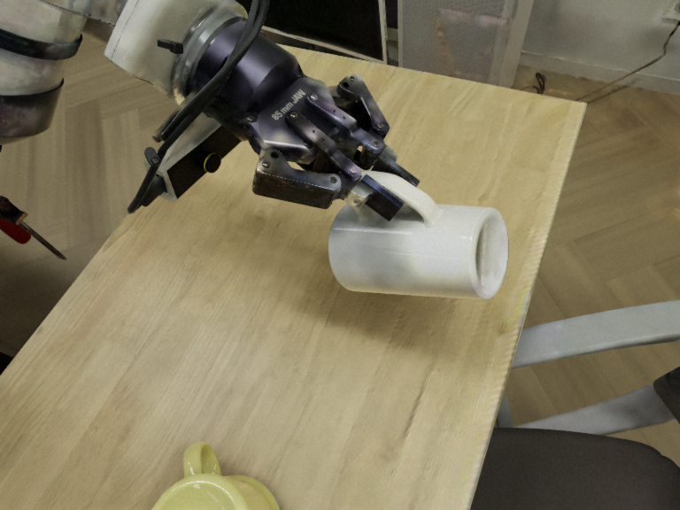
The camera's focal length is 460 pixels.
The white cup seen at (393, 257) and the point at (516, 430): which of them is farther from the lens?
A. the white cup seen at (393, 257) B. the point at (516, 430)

B

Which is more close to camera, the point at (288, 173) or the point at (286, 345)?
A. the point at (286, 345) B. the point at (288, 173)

B

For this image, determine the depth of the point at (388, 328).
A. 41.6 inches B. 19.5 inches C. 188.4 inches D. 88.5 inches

B

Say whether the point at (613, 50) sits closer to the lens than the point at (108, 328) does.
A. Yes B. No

B

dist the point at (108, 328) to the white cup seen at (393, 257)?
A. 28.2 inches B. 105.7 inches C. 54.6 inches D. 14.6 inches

D

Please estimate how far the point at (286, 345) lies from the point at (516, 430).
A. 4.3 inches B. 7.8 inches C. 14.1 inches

C

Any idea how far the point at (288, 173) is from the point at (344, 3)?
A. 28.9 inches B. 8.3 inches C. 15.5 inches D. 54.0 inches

D

